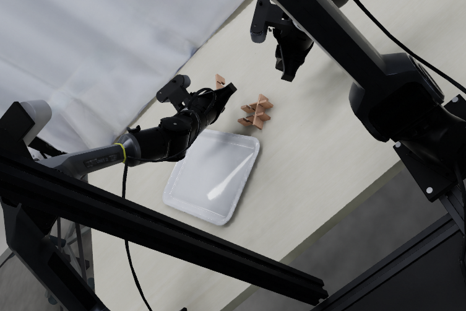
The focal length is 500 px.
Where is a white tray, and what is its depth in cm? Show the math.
Pixel: (210, 182)
Edge pixels: (192, 215), (227, 132)
Size in the image = √((227 − 192)² + (215 − 132)²) = 90 px
True size ≈ 19.4 cm
Distance from the camera = focal length × true size / size in the image = 500 × 19.4 / 90 = 107.8 cm
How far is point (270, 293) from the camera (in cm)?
181.9
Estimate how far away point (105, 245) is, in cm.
127.2
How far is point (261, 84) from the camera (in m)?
1.123
